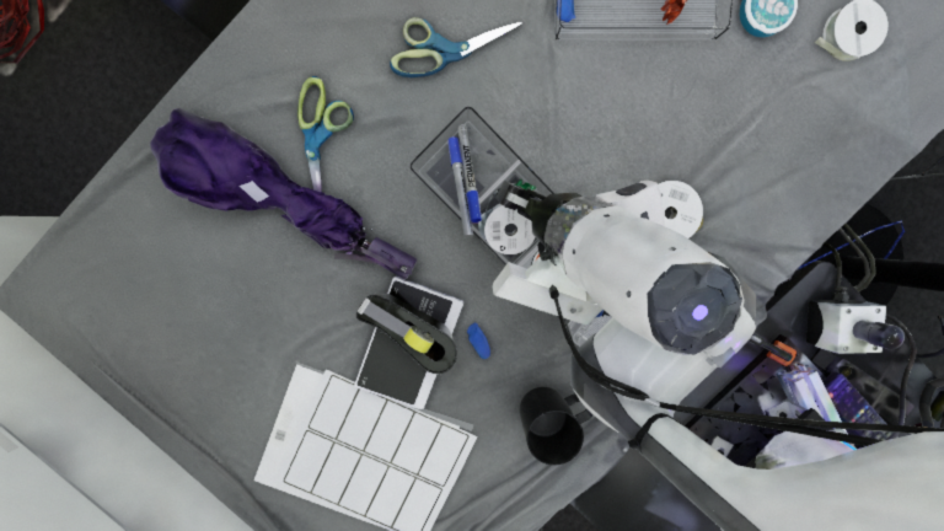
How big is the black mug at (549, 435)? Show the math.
Actual size ~ 11.1 cm
Endpoints: (543, 463), (560, 393)
Apparent size = sqrt((560 - 543)**2 + (463 - 393)**2) = 72 px
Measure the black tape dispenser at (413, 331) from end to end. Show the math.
Actual size ~ 15.8 cm
Endpoints: (367, 296), (454, 362)
Apparent size = sqrt((454 - 367)**2 + (362 - 296)**2) = 109 px
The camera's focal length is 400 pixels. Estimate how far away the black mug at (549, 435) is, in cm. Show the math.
Depth = focal length * actual size / apparent size = 400 * 11.1 / 72 = 61.7 cm
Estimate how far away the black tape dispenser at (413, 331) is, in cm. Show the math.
Depth = focal length * actual size / apparent size = 400 * 15.8 / 109 = 58.0 cm
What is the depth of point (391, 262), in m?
0.617
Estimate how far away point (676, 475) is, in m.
0.281
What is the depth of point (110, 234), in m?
0.641
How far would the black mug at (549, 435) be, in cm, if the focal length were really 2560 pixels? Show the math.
Depth = focal length * actual size / apparent size = 2560 * 11.1 / 72 = 394.7 cm
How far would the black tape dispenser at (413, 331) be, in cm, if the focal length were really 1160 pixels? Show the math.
Depth = focal length * actual size / apparent size = 1160 * 15.8 / 109 = 168.1 cm
